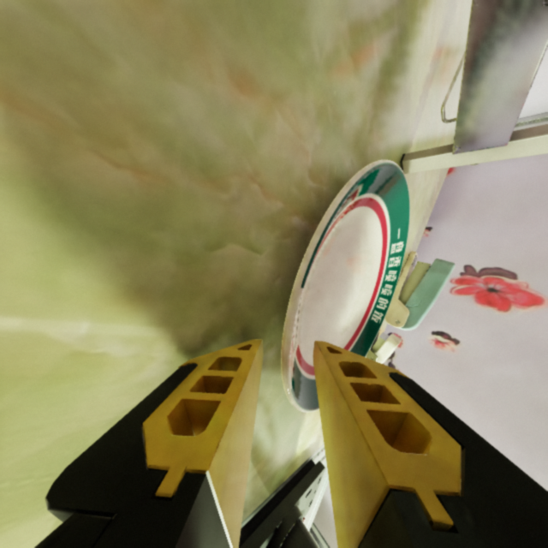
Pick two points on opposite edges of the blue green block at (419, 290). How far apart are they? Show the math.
True span ~ 13.4 cm
Edges: (404, 330), (430, 263)
Span in the image = sqrt((430 - 404)**2 + (330 - 263)**2) = 72 px
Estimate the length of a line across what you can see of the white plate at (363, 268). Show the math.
True span ~ 17.1 cm
Edges: (298, 410), (391, 161)
Span in the image = sqrt((391 - 298)**2 + (410 - 161)**2) = 266 px
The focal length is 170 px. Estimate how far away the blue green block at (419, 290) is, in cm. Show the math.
Distance from the camera = focal length * true span / span in the image = 170 * 13.4 / 72 = 31.6 cm
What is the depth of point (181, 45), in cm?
4.9
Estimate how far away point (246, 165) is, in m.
0.07
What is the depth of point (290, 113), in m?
0.08
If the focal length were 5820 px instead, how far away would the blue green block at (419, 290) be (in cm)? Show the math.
Distance from the camera = focal length * true span / span in the image = 5820 * 13.4 / 72 = 1083.2 cm
